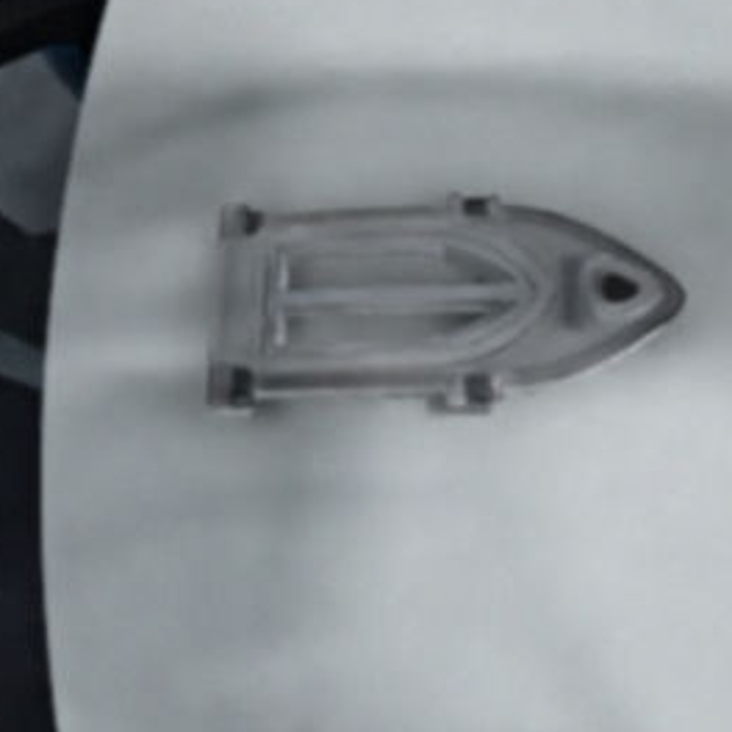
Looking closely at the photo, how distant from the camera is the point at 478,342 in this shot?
0.361 feet

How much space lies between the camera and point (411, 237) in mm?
118

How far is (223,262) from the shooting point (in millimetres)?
119

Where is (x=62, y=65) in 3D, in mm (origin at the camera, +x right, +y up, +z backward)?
(-238, 236, -499)

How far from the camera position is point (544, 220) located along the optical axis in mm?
116

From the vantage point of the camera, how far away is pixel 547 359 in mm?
110

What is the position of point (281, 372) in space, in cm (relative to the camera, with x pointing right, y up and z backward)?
(-1.3, -0.1, -11.5)

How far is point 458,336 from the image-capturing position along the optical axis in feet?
0.37

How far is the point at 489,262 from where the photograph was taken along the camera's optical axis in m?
0.12

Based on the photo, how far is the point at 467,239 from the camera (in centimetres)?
11.6

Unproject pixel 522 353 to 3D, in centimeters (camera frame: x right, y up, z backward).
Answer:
(2.4, 0.2, -11.1)

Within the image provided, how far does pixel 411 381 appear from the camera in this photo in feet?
0.37

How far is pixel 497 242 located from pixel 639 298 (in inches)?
0.95

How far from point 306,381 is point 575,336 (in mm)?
43
